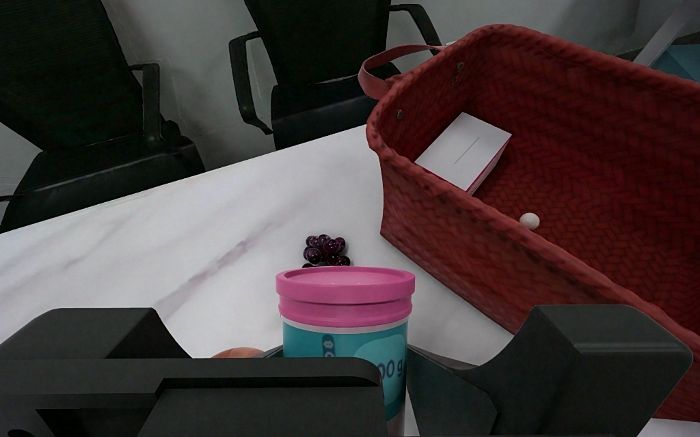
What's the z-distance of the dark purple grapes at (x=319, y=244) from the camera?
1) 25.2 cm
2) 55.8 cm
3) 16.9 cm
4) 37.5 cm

4

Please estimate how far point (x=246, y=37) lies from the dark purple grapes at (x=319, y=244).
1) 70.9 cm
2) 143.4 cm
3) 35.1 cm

1

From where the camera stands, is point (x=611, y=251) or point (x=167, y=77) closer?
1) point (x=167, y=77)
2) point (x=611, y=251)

2

